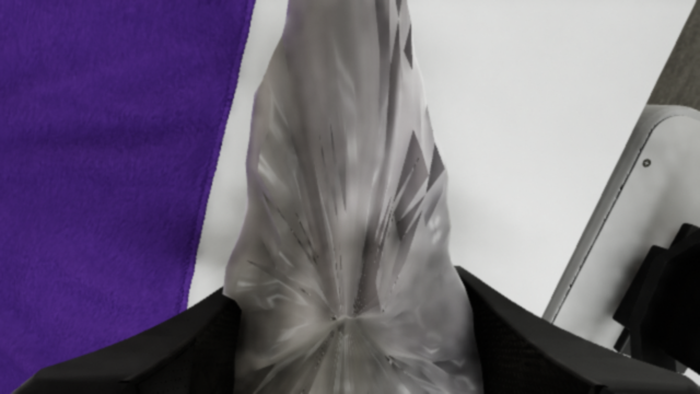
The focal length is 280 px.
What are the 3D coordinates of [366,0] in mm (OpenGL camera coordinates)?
(4, 51, -74)

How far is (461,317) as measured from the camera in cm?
8.3

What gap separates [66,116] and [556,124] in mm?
227

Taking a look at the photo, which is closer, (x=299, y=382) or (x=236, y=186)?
(x=299, y=382)

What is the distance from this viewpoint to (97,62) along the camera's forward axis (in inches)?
4.94

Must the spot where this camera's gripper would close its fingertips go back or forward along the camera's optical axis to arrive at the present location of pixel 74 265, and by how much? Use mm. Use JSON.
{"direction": "forward", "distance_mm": 20}

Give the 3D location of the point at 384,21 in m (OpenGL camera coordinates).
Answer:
(0.009, 0.047, -0.076)

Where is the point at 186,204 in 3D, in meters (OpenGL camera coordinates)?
(-0.079, -0.003, -0.136)

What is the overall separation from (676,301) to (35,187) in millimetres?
519

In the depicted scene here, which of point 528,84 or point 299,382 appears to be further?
point 528,84

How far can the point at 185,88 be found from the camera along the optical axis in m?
0.126

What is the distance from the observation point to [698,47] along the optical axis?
824 mm

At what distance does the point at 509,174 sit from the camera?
0.446ft

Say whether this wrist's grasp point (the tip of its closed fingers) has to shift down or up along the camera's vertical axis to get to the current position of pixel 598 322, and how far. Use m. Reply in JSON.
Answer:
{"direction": "down", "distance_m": 0.116}

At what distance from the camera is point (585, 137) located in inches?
5.24

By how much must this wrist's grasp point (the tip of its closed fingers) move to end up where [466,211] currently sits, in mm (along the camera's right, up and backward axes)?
(55, 29, -20)

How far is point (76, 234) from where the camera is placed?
0.138 metres

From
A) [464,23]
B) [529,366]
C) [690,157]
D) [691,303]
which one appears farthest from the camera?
[690,157]

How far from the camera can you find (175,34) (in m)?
0.124

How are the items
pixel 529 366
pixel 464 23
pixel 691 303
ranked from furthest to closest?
pixel 691 303
pixel 464 23
pixel 529 366

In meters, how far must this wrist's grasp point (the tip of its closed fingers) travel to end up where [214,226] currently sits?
0.076

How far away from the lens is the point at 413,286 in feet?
0.269

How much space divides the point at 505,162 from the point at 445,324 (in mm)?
89

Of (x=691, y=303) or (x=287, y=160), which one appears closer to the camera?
(x=287, y=160)

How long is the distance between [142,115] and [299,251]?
0.109m

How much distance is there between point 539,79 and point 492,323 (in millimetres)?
112

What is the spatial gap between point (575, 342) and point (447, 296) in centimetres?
3.1
